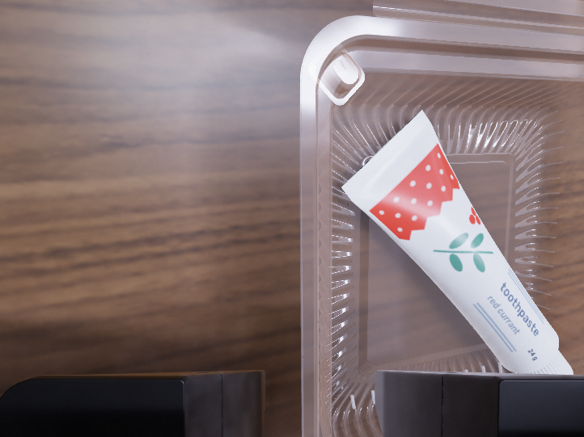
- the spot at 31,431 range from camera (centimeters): 7.3
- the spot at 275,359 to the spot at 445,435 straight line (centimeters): 8.3
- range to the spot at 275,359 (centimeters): 16.5
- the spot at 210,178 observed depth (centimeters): 14.8
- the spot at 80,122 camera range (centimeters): 13.3
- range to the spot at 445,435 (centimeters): 9.0
